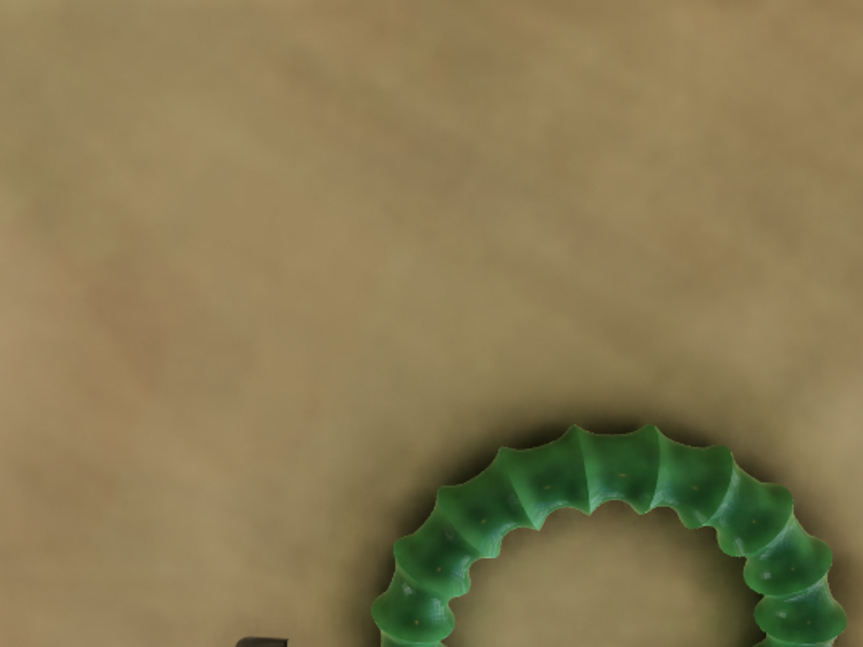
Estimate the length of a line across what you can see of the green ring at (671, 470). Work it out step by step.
Physical size ≈ 6.0 cm
Edges: (375, 599), (833, 599)
Size in pixels = 833 − 375 = 458 px
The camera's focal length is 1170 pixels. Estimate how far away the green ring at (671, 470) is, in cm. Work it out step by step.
Distance = focal length × physical size / size in pixels = 1170 × 6.0 / 458 = 15.3 cm
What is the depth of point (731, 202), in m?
0.14
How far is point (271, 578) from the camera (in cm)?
16.4
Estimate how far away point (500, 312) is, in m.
0.15
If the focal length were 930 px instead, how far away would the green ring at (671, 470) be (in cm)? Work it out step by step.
Distance = focal length × physical size / size in pixels = 930 × 6.0 / 458 = 12.2 cm
